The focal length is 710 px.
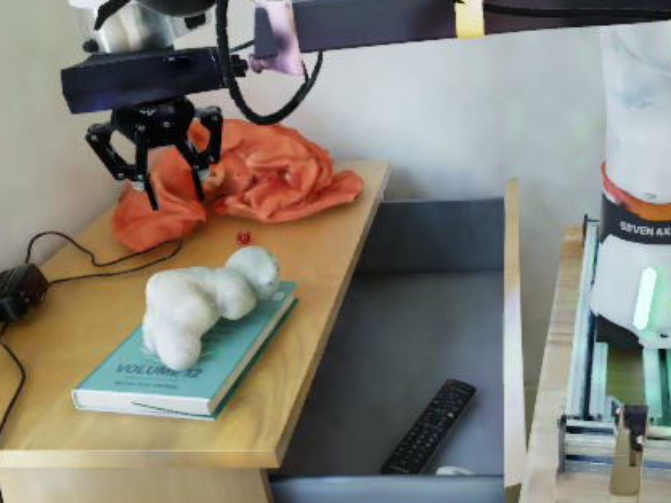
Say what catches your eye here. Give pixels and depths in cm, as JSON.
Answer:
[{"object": "white plush toy", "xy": [257, 269], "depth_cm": 85.7}]

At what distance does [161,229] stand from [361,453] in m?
0.461

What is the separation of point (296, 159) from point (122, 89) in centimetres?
52.9

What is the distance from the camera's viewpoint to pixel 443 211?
136.5cm

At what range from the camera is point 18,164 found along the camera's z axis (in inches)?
45.54

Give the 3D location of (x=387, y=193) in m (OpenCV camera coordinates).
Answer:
(0.112, -0.121, 1.488)

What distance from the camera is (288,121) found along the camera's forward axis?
146.3cm

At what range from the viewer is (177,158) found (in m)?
1.192

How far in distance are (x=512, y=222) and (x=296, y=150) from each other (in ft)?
1.254

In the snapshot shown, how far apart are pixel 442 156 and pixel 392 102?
0.147m

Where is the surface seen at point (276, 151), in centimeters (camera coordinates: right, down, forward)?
(-9.3, -16.5, 121.5)

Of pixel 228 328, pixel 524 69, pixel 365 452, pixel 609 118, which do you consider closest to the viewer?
pixel 609 118

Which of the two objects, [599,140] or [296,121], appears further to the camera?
[296,121]

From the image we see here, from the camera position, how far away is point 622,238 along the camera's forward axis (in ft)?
2.341

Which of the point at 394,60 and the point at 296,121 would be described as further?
the point at 296,121

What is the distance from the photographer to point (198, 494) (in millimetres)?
747

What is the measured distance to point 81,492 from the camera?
2.550ft

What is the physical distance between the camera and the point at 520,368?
81.0 centimetres
